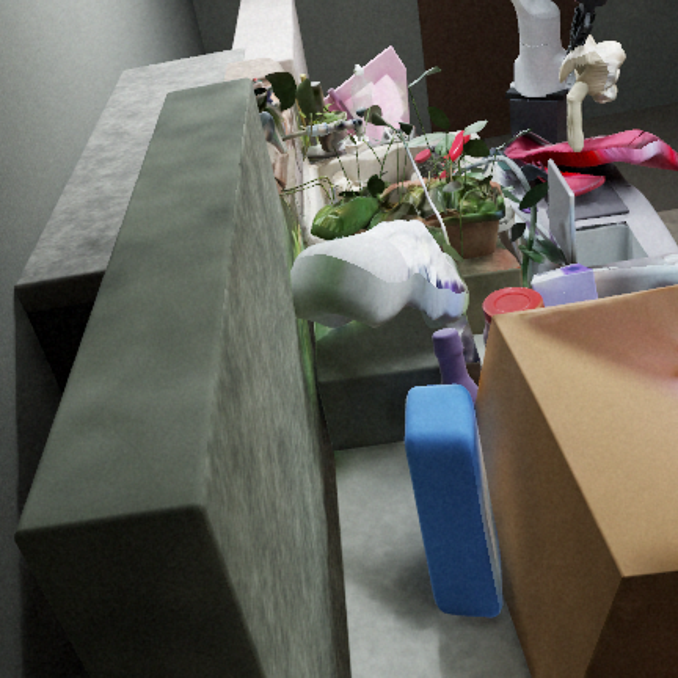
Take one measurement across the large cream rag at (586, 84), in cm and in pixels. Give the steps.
Actual size: about 23.3 cm
Endpoints: (571, 148), (597, 44)
Apparent size = sqrt((597 - 571)^2 + (148 - 44)^2) = 107 px
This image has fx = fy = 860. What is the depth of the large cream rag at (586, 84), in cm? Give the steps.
Depth = focal length * actual size / apparent size = 860 * 23.3 / 107 = 187.3 cm
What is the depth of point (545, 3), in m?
2.324
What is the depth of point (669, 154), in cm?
219.1
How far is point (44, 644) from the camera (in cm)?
148.5
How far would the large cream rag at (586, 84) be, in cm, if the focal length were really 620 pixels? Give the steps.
Depth = focal length * actual size / apparent size = 620 * 23.3 / 107 = 135.0 cm
